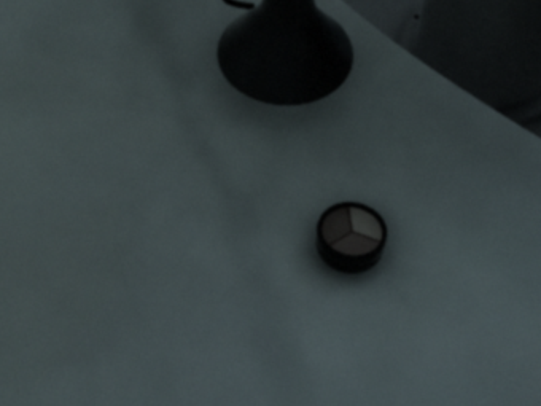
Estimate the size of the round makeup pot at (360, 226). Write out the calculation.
Physical size: about 5.3 cm
Edges: (351, 202), (351, 273)
Size in the image = 273 - 202 = 71 px
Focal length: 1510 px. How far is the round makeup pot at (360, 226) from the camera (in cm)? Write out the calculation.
Distance = focal length * physical size / size in the image = 1510 * 5.3 / 71 = 112.7 cm
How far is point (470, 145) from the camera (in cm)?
113.6
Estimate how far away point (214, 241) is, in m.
1.07
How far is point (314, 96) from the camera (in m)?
1.11
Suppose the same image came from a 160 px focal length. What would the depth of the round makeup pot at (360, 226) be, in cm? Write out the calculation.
Distance = focal length * physical size / size in the image = 160 * 5.3 / 71 = 11.9 cm
